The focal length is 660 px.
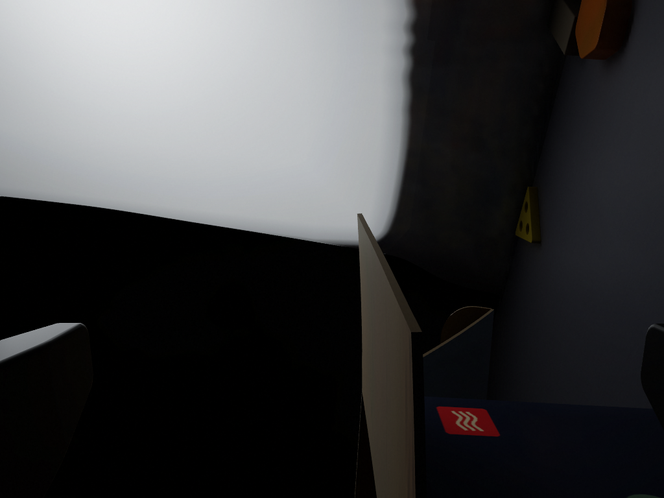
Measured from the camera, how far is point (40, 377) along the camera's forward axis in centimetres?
8.6

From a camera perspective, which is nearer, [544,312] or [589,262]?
[589,262]

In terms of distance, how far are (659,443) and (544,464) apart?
0.140ft

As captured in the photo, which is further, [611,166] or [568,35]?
[568,35]

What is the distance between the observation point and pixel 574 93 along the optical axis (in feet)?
1.606

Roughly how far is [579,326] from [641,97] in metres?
0.159

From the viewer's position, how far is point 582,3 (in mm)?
439

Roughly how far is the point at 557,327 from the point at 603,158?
13.7 centimetres

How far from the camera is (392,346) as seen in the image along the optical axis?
0.117m

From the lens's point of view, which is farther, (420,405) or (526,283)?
(526,283)

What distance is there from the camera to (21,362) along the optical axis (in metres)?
0.082

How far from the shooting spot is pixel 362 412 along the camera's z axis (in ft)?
0.742

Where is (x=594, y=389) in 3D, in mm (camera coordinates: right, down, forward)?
(168, 90, 425)

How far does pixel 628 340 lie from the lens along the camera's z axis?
381 mm

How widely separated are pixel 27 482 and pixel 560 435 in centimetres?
16.0

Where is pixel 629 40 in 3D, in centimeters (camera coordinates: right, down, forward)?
(18.0, -12.6, 40.1)

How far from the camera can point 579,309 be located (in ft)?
1.501
